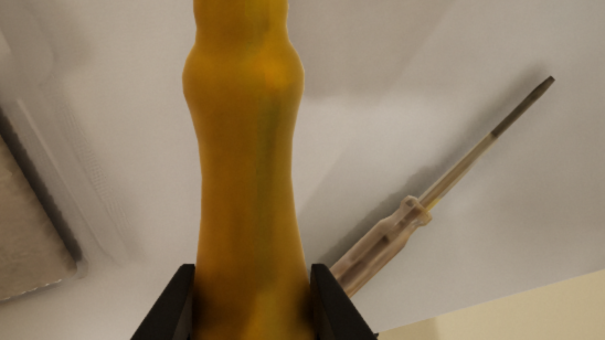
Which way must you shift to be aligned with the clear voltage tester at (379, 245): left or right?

Right

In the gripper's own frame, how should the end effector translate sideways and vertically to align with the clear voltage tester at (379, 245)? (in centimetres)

Right: 4 centimetres and down: 3 centimetres

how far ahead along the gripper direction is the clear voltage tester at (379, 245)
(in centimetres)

Around 4 centimetres

